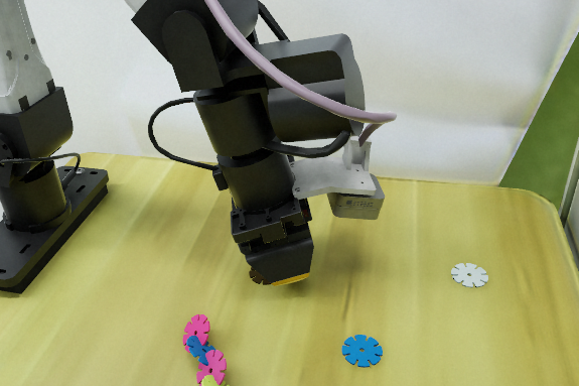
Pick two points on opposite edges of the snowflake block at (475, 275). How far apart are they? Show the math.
Real size ~ 2.8 cm
Opposite edges: (457, 275), (488, 275)
Size in pixels = 488 - 457 = 31 px
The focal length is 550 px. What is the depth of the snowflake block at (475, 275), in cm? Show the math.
Depth = focal length * real size / size in pixels = 550 * 2.8 / 31 = 49.7 cm
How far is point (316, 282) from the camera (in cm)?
52.8
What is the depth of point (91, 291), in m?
0.535
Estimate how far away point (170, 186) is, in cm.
68.1
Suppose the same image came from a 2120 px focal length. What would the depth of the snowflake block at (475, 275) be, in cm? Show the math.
Depth = focal length * real size / size in pixels = 2120 * 2.8 / 31 = 191.5 cm
